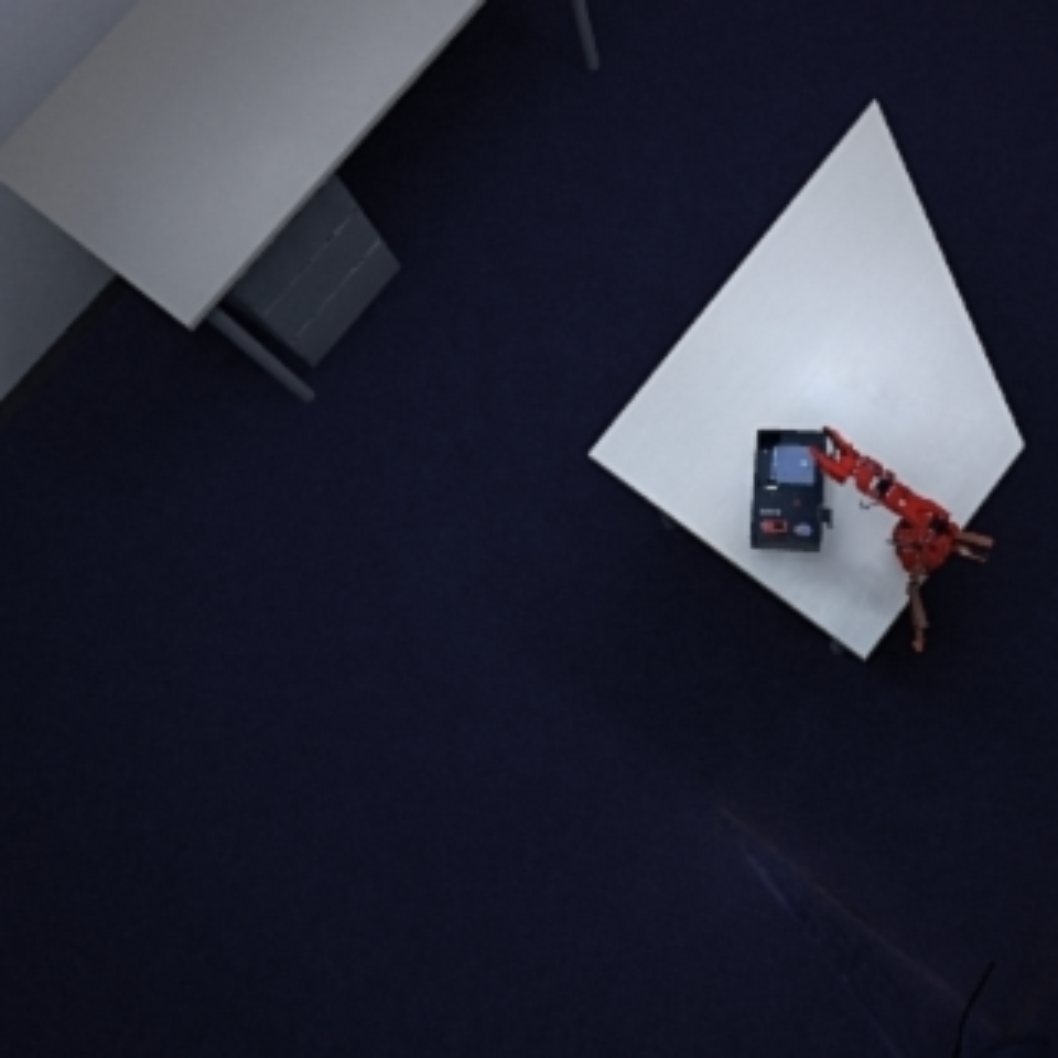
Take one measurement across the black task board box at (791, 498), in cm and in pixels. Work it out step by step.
Physical size ≈ 27.3 cm
Opposite edges: (791, 429), (791, 552)
Size in the image = 552 - 429 = 123 px
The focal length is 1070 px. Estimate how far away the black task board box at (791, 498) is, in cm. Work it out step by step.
Depth = focal length * physical size / size in the image = 1070 * 27.3 / 123 = 237.5 cm
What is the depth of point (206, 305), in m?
2.680
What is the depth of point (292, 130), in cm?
277.9
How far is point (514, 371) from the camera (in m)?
3.348
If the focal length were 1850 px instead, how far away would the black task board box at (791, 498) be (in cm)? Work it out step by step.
Depth = focal length * physical size / size in the image = 1850 * 27.3 / 123 = 410.6 cm
